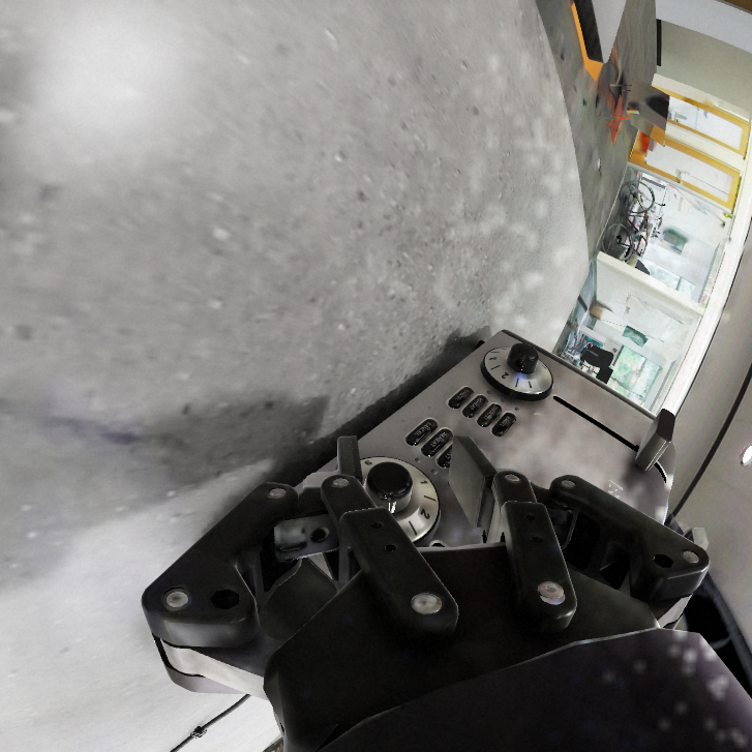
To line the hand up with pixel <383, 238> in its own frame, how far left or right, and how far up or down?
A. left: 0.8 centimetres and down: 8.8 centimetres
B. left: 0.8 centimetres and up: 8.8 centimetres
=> B. left: 0.8 centimetres and up: 8.8 centimetres
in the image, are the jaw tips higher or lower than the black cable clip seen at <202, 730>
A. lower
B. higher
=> B. higher
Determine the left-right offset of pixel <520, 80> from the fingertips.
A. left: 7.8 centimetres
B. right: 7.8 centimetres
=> B. right: 7.8 centimetres
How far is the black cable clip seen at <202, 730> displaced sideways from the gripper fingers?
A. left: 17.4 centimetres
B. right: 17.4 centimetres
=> A. left: 17.4 centimetres
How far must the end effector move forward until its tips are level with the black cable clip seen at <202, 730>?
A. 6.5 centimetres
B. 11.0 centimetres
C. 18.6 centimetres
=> A. 6.5 centimetres
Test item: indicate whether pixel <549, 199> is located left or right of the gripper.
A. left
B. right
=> B. right
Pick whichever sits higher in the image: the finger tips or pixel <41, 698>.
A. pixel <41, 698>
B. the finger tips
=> B. the finger tips
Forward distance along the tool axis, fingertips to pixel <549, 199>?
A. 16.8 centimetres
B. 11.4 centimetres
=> A. 16.8 centimetres
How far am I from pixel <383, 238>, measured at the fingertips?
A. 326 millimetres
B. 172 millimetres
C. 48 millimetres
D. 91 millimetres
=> D. 91 millimetres
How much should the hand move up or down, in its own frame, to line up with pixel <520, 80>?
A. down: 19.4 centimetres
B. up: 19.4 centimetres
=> B. up: 19.4 centimetres
